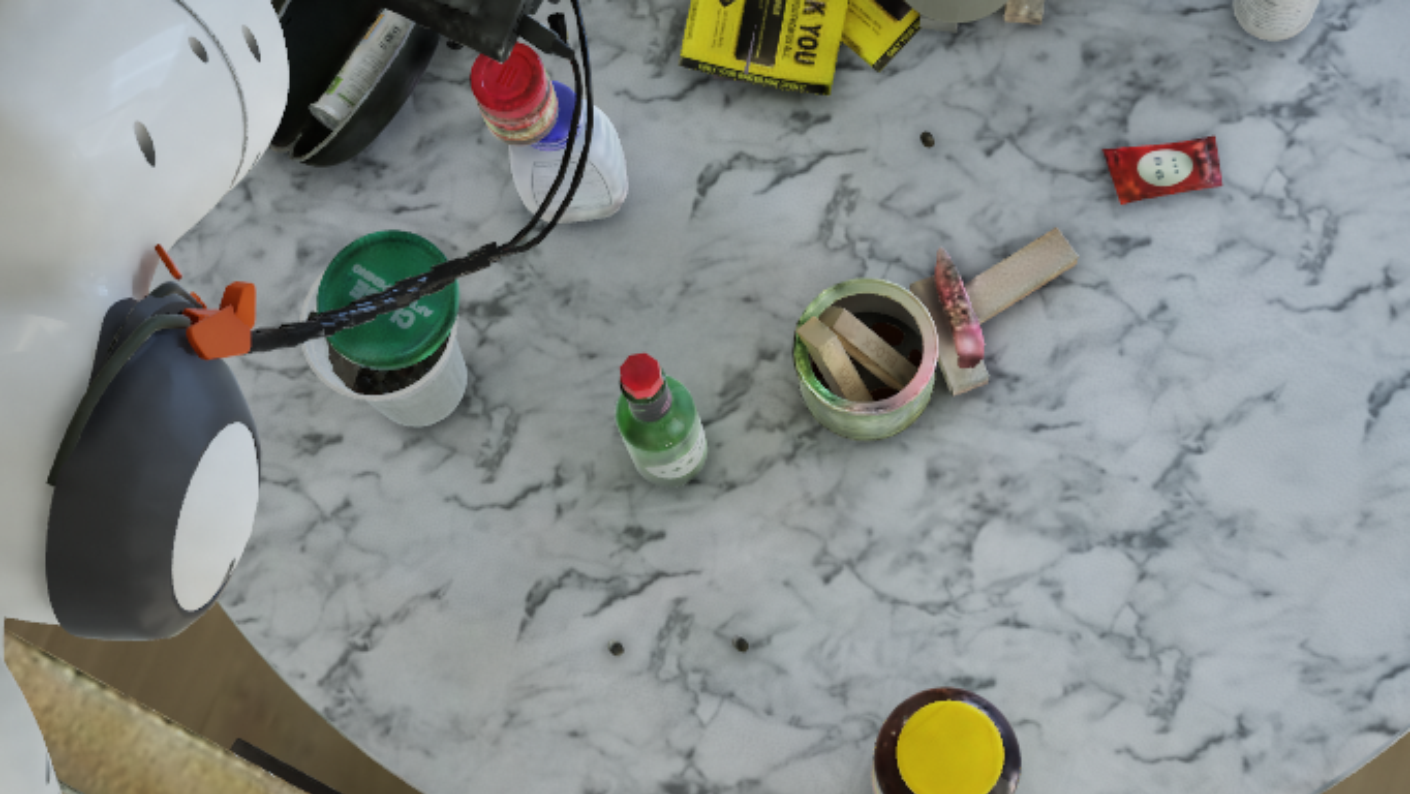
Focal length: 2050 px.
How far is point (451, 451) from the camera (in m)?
1.329
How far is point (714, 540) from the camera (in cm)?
129.3
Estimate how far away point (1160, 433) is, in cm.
127.5
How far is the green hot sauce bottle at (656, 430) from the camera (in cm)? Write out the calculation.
Real size: about 4.7 cm
Endpoints: (624, 442), (698, 415)
Apparent size = sqrt((698 - 624)^2 + (442 - 415)^2) = 79 px
Distance from the camera = focal length * real size / apparent size = 2050 * 4.7 / 79 = 122.0 cm
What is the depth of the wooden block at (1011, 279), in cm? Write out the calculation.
Real size: about 7.3 cm
Endpoints: (972, 304), (1069, 244)
Apparent size = sqrt((1069 - 972)^2 + (304 - 244)^2) = 114 px
Distance from the camera = focal length * real size / apparent size = 2050 * 7.3 / 114 = 131.3 cm
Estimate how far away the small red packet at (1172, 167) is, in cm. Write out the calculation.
Real size: about 6.8 cm
Endpoints: (1112, 177), (1219, 161)
Apparent size = sqrt((1219 - 1112)^2 + (177 - 161)^2) = 108 px
Distance from the camera = focal length * real size / apparent size = 2050 * 6.8 / 108 = 129.1 cm
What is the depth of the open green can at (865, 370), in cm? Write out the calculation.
Real size: about 10.3 cm
Endpoints: (865, 277), (865, 440)
Apparent size = 440 - 277 = 163 px
Distance from the camera = focal length * real size / apparent size = 2050 * 10.3 / 163 = 129.5 cm
